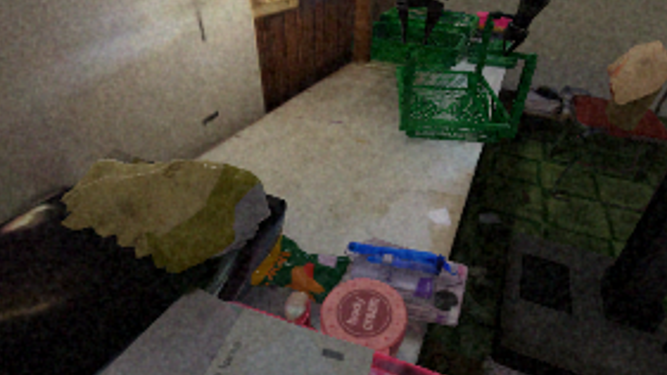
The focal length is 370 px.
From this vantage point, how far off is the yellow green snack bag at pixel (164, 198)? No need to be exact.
~15 in
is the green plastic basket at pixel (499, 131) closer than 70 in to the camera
yes
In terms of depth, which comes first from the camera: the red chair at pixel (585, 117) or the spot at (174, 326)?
the spot at (174, 326)
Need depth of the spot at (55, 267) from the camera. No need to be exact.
~16 in
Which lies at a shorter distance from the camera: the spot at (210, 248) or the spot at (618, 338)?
the spot at (210, 248)
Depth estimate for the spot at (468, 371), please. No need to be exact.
~44 in
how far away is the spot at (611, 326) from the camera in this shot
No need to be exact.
~39 in
